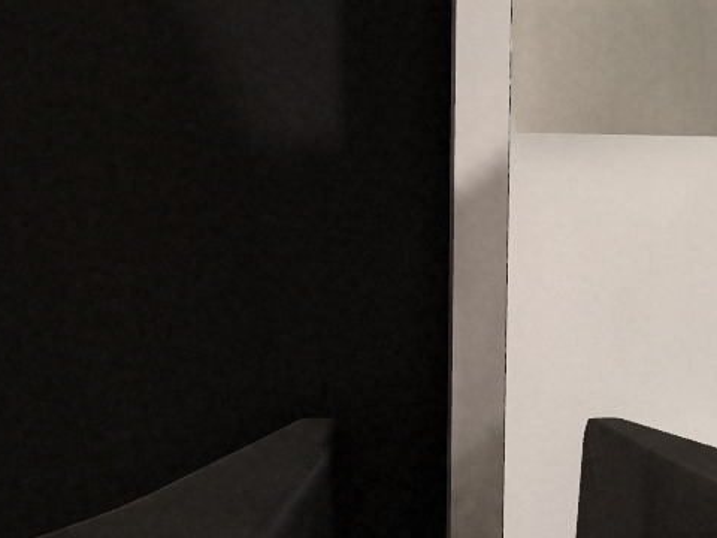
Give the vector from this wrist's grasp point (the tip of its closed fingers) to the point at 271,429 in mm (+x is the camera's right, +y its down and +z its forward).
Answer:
(-15, -4, 6)

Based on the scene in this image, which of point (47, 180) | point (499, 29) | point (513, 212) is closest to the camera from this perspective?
point (499, 29)

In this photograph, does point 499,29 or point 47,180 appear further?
point 47,180

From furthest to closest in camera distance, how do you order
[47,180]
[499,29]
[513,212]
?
1. [513,212]
2. [47,180]
3. [499,29]

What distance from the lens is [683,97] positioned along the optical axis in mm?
99

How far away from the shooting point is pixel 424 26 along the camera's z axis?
0.074 meters

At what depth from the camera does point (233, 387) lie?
8.5cm

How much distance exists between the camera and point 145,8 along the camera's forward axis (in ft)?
0.278

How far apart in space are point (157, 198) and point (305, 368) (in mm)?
20

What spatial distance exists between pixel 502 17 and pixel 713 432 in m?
0.100

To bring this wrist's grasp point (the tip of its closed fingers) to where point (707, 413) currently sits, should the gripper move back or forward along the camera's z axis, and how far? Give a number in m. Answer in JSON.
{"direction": "forward", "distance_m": 0.070}

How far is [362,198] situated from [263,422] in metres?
0.021

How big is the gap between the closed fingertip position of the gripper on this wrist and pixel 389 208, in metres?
0.023

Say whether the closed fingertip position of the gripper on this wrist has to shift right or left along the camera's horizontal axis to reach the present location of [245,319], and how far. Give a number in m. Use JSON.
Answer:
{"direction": "left", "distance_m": 0.017}

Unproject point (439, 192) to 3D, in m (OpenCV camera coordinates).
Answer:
(0.006, -0.006, 0.075)

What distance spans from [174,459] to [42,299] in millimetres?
20

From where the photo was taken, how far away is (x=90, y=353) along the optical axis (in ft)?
0.298

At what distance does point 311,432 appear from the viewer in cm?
6.6

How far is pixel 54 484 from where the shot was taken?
0.309 feet

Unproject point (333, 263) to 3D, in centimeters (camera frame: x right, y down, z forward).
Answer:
(-0.2, 0.0, 7.9)

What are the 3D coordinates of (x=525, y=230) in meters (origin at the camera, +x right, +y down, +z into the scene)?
(0.022, -0.005, 0.132)

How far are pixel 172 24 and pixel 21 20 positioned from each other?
0.016 metres

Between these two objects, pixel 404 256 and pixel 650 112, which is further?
pixel 650 112

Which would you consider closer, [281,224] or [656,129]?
[281,224]

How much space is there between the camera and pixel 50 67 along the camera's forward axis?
9.0 centimetres

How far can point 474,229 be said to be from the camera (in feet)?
0.201
